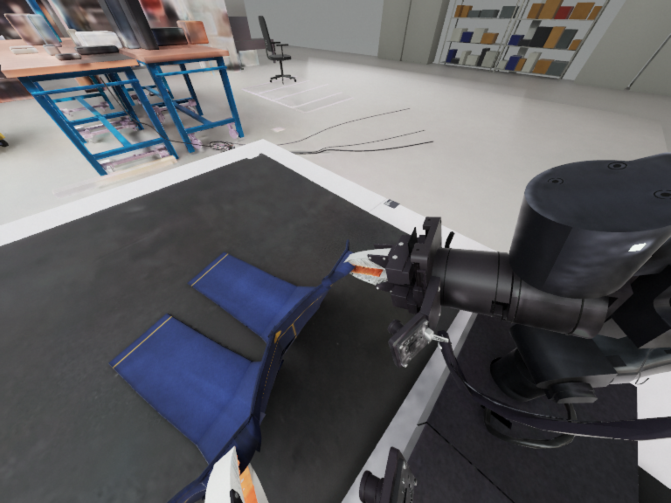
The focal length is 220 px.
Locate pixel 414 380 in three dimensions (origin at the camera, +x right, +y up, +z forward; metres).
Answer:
(0.141, -0.230, 0.391)

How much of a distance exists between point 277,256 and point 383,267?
411 millimetres

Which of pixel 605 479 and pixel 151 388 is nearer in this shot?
pixel 605 479

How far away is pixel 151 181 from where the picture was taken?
2.831ft

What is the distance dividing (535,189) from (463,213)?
206.3 centimetres

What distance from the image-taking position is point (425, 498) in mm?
268

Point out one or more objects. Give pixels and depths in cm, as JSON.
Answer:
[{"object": "blue trousers", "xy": [190, 398], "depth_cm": 36.5}]

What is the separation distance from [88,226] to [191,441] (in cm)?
72.0

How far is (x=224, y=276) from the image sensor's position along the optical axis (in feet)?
1.754

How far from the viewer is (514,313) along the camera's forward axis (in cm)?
16.7

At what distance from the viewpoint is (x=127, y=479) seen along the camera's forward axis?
305mm

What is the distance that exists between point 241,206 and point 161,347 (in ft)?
1.512

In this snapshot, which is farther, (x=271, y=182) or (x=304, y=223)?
(x=271, y=182)

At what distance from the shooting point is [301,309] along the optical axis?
0.859ft

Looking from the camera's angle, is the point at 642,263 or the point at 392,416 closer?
the point at 642,263

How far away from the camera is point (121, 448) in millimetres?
327

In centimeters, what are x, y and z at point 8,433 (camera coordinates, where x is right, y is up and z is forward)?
(-50.4, -28.1, 33.8)

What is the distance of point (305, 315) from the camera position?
29.0cm
